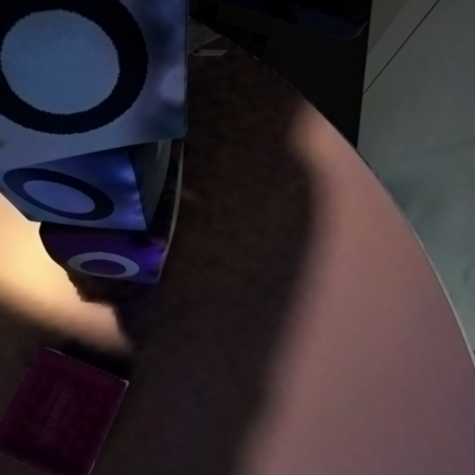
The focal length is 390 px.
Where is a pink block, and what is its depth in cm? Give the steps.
Location: (35, 434)
Edge pixels: (15, 395), (106, 435)
Apparent size = √((106 - 15)² + (435 - 395)²) = 99 px
Real size ≈ 5.4 cm
Depth = focal length · real size / apparent size = 390 · 5.4 / 99 = 21.3 cm
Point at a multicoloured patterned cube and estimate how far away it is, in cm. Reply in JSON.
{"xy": [68, 249], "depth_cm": 23.6}
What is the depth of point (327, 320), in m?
0.301
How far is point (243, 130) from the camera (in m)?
0.356
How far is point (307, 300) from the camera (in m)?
0.305
